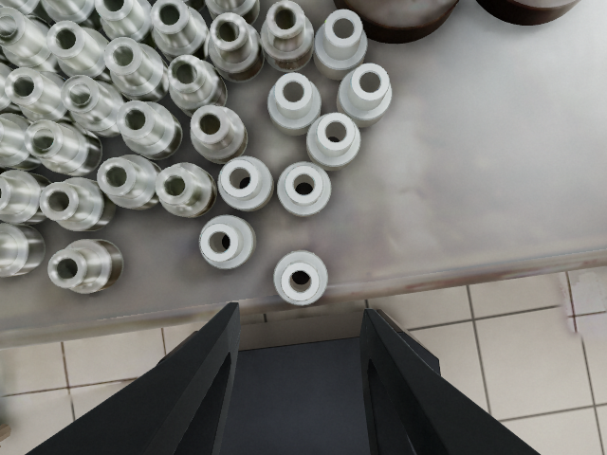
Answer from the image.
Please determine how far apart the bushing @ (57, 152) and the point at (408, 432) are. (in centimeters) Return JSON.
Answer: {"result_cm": 19.5}
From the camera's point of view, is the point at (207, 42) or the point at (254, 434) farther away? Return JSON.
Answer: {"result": "point at (254, 434)"}
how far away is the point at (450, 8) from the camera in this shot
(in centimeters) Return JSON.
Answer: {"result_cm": 18.4}
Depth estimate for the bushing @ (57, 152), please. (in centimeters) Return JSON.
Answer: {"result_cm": 17.2}
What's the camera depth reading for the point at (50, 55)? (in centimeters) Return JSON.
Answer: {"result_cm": 18.8}
